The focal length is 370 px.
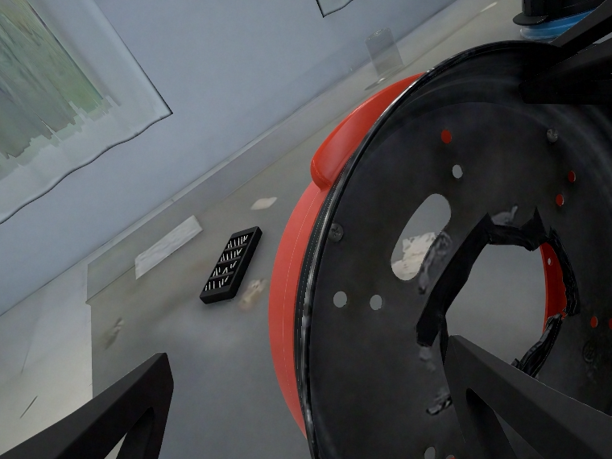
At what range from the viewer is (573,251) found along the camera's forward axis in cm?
20.8

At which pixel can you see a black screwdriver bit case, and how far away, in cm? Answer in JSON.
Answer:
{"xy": [240, 246], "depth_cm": 59.1}

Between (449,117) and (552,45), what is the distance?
48 millimetres

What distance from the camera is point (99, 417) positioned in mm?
76

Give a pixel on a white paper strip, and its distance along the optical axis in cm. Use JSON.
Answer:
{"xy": [175, 241], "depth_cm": 77.4}

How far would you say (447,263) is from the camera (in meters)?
0.172

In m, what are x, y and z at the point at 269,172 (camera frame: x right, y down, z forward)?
(-0.082, -0.127, 0.837)

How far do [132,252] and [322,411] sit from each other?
819 mm

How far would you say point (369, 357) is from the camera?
0.507 ft

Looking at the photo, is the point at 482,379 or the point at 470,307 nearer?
the point at 482,379

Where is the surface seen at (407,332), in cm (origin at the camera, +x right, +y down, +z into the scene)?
(4.4, 4.5, 16.2)

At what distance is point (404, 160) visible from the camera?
0.164 metres

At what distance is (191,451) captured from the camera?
0.352 metres

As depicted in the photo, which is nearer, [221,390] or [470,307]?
[470,307]

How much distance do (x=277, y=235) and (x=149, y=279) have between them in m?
0.277

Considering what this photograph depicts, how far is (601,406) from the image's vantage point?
0.214 m

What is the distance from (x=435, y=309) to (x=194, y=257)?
573 mm

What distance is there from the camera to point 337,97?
3.456 feet

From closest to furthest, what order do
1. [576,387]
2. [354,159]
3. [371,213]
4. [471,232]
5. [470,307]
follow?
[354,159] → [371,213] → [471,232] → [576,387] → [470,307]
